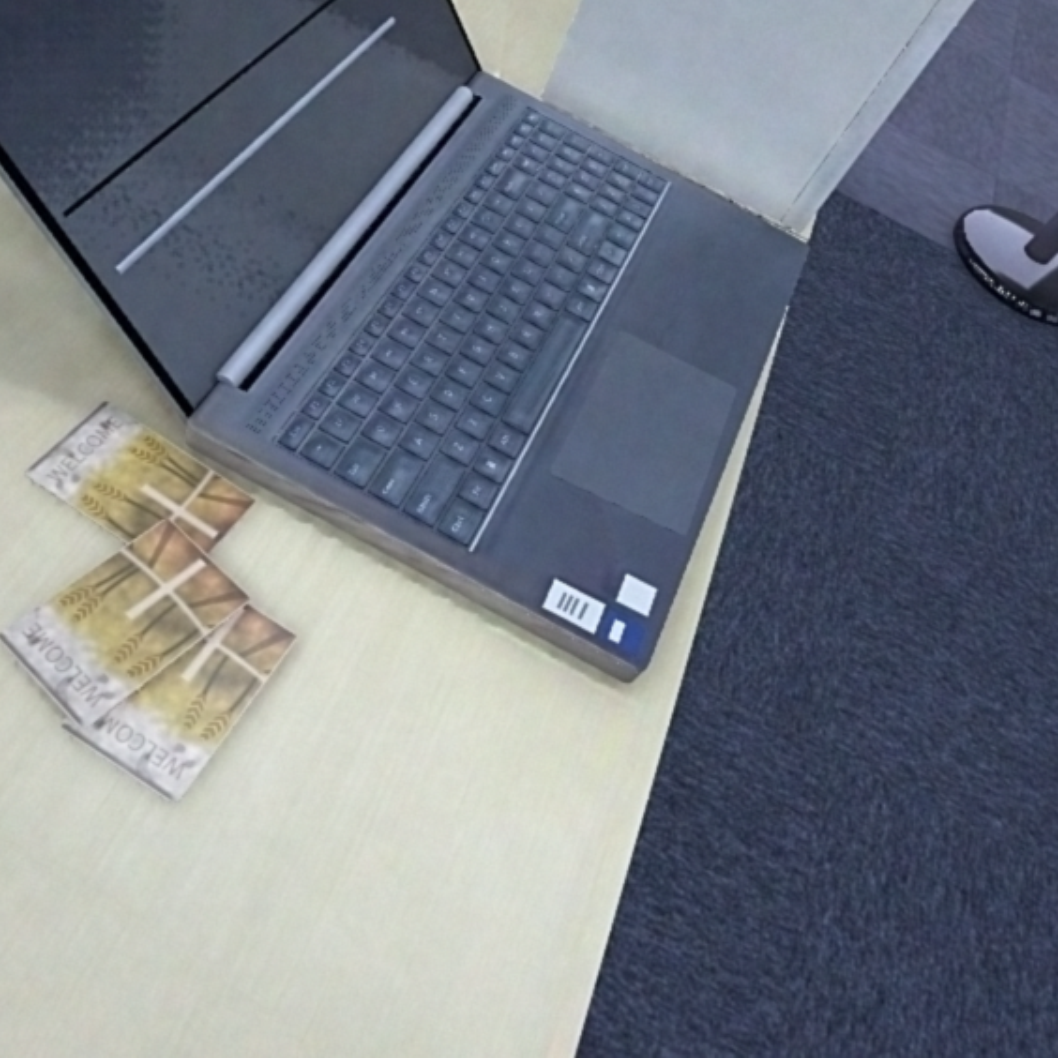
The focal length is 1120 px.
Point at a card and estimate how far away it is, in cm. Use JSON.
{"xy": [158, 715], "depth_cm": 43.7}
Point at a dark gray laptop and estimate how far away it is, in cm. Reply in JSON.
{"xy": [417, 252], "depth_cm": 61.5}
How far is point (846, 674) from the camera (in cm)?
151.5
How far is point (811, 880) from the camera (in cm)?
132.1
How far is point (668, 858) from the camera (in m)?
1.286
